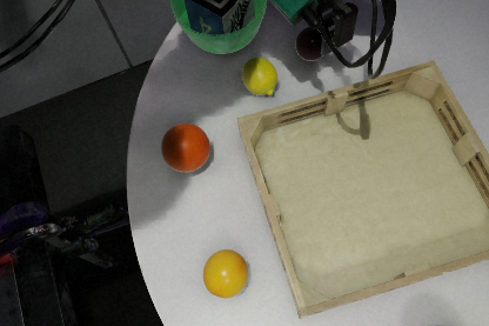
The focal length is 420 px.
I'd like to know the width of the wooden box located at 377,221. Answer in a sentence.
It's about 11.9 inches across.
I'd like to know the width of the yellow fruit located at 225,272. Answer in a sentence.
It's about 2.2 inches across.
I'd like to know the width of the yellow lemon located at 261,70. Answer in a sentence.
It's about 2.1 inches across.
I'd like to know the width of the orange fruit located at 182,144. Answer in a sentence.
It's about 2.7 inches across.
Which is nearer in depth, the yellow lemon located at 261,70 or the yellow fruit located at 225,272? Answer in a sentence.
I'd say the yellow fruit.
